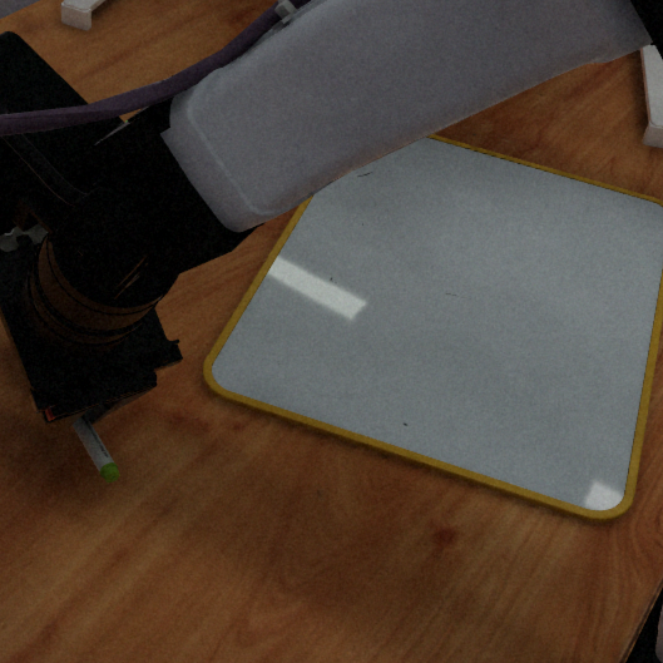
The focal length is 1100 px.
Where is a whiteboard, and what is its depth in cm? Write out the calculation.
Position in the image: (533, 312)
Opposite edges: (274, 245), (653, 370)
Size in pixels = √((653 − 274)² + (370 − 245)²) = 399 px
True size ≈ 28.1 cm
Depth = focal length × true size / size in pixels = 1100 × 28.1 / 399 = 77.5 cm
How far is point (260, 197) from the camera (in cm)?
37.9
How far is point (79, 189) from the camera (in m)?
0.417
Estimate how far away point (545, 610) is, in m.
0.607
